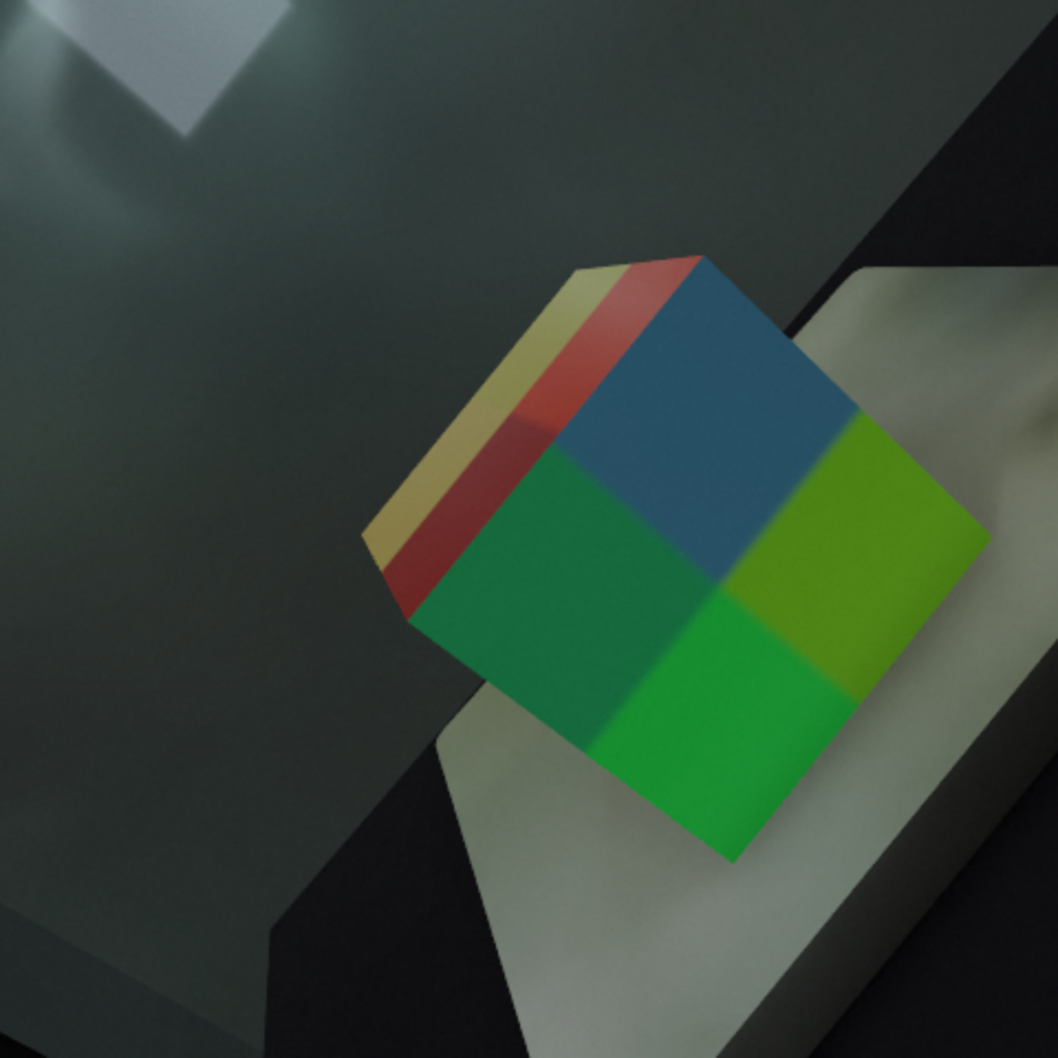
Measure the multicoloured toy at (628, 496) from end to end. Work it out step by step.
True span ≈ 6.3 cm
Opposite edges: (485, 382), (870, 690)
Span in the image = √((870 − 485)² + (690 − 382)²) = 493 px
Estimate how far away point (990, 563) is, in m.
0.133
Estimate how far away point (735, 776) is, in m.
0.132
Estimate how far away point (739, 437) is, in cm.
12.5
